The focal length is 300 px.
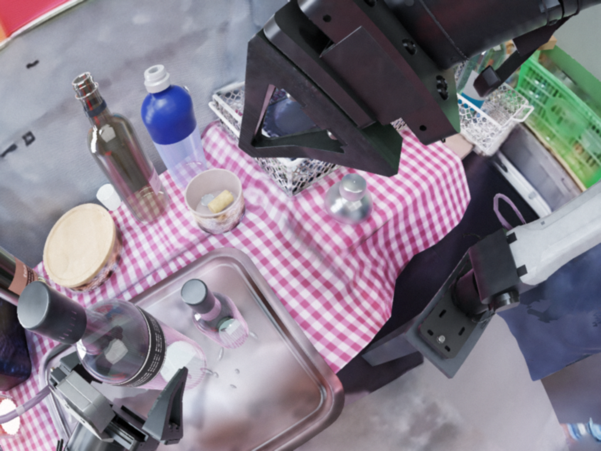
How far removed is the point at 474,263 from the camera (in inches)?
12.61

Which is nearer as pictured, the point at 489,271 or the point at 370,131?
the point at 370,131

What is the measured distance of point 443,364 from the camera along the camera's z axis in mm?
379

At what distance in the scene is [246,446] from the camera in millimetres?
316

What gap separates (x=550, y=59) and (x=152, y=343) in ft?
4.806

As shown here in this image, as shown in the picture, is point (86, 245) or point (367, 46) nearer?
point (367, 46)

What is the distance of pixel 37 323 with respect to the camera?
118 mm

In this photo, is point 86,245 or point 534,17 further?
point 86,245

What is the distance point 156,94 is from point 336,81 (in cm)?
37.7

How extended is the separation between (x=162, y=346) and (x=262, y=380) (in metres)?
0.180

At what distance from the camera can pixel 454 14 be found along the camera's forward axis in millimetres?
70

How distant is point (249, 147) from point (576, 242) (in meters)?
0.303

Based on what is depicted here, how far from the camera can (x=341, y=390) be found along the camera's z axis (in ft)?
1.173

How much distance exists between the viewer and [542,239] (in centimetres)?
24.2

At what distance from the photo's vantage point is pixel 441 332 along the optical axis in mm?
374

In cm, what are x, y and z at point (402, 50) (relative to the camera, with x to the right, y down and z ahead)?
(2.9, -4.9, 7.2)

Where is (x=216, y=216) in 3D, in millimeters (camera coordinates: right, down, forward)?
(-124, -13, 438)
